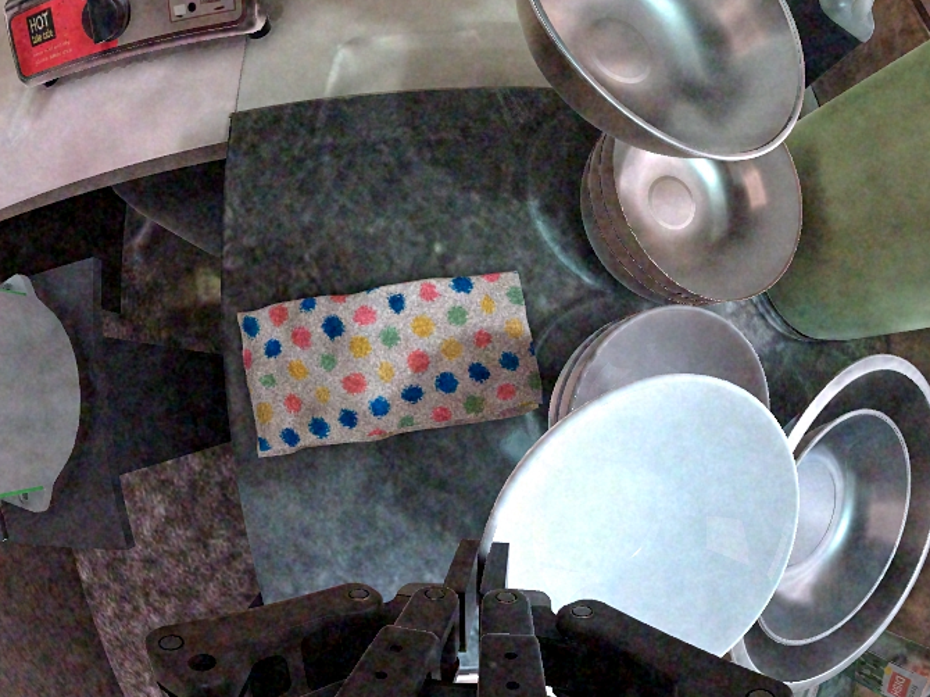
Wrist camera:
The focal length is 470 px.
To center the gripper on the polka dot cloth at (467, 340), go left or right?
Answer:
left
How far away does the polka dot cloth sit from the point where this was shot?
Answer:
approx. 0.312 meters
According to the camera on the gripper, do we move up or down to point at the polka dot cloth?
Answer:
up
